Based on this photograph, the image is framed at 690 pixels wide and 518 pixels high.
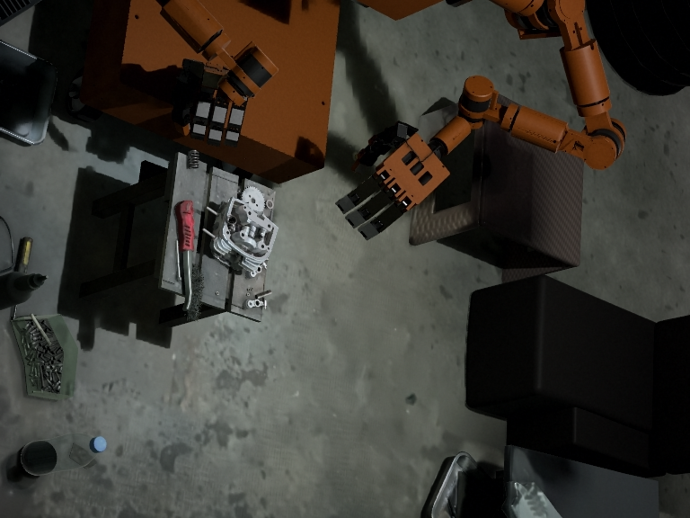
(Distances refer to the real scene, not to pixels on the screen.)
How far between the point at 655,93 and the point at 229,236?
2217 millimetres

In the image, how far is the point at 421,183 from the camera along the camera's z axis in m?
3.457

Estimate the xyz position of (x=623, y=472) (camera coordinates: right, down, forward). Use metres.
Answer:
(0.775, 0.595, 4.504)

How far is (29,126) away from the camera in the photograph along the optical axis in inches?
141.70

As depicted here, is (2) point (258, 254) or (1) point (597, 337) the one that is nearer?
(2) point (258, 254)

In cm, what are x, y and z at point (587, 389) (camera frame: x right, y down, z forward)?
(64.5, 34.8, 430.8)

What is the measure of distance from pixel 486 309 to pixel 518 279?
0.184 metres

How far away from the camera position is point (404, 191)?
342.4 cm

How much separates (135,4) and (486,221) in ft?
3.772

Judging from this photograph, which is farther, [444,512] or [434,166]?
[444,512]

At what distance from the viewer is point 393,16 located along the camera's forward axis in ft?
11.351

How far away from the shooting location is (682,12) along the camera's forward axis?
483.9 centimetres

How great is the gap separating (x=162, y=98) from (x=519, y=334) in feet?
4.232

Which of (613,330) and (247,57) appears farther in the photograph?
(613,330)

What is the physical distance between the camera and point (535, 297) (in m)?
4.276

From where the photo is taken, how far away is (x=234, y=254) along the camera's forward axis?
11.401 ft

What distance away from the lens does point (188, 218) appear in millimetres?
3402
